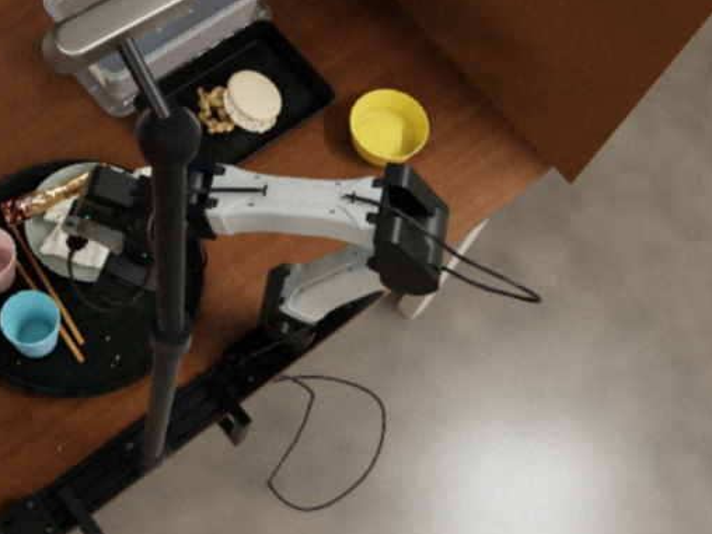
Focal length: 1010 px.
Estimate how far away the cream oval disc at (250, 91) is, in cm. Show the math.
True size ~ 9.1 cm
Edges: (233, 74), (276, 117)
Size in the image = sqrt((276 - 233)**2 + (117 - 74)**2) = 61 px
Distance = focal length * true size / size in the image = 1010 * 9.1 / 61 = 150.7 cm
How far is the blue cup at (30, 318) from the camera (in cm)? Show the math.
True size ~ 8.7 cm
Edges: (30, 290), (30, 355)
Size in the image = 355 - 290 = 65 px
Distance = focal length * true size / size in the image = 1010 * 8.7 / 65 = 135.2 cm
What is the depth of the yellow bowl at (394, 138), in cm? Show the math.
True size ~ 11.9 cm
Edges: (350, 128), (428, 128)
Size in the image = 428 - 350 = 78 px
Distance = focal length * true size / size in the image = 1010 * 11.9 / 78 = 154.1 cm
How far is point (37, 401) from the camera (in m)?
1.36
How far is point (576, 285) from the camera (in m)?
2.33
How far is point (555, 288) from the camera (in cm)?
231.9
